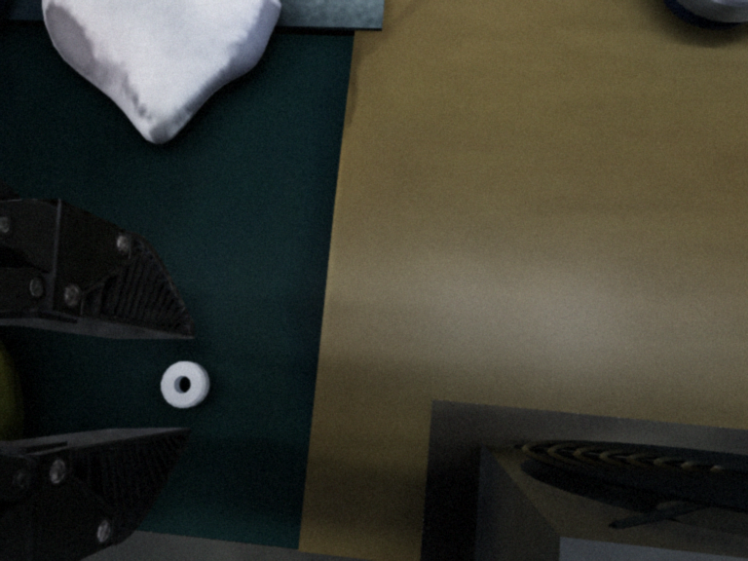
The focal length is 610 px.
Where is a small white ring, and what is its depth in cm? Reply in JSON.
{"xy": [188, 368], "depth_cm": 21.2}
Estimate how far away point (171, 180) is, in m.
0.23
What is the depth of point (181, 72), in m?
0.21
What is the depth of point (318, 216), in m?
0.22
